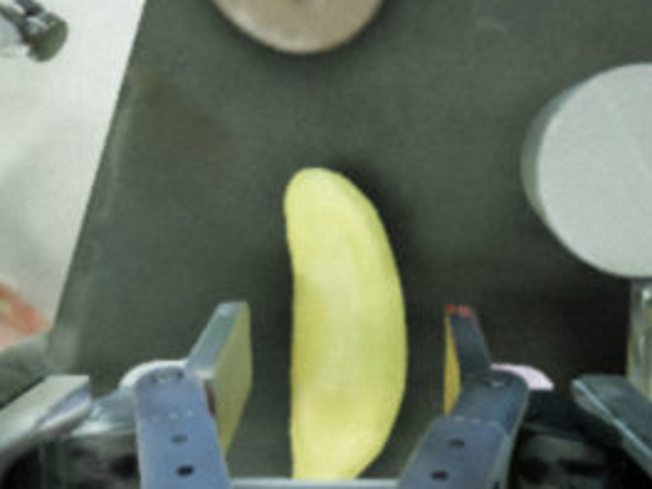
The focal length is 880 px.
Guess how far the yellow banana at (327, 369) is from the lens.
roughly 22.3 centimeters

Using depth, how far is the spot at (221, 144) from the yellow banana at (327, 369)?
roughly 7.3 centimeters

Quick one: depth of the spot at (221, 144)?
roughly 25.2 centimeters

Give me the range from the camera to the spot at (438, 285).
roughly 24.5 centimeters

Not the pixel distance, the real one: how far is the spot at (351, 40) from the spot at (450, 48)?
roughly 2.7 centimeters

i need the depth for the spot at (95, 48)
roughly 100.9 centimeters

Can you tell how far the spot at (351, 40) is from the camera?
roughly 24.2 centimeters

